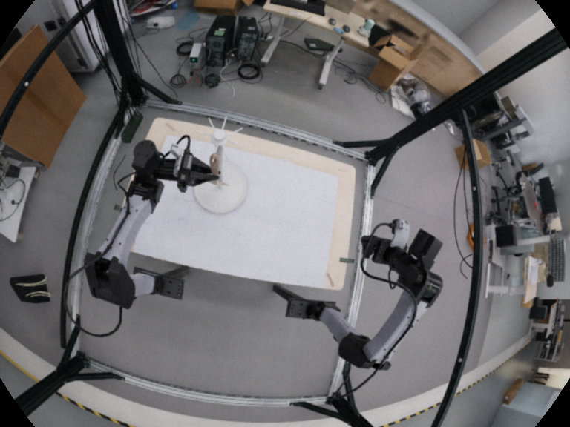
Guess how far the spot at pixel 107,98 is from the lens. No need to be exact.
about 1.3 m
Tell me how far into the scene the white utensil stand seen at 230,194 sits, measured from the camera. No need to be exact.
about 0.9 m
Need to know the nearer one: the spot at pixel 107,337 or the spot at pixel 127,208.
the spot at pixel 127,208
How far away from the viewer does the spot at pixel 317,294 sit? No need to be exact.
about 1.6 m
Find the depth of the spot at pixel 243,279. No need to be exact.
about 1.4 m
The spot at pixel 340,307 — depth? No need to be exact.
about 1.6 m
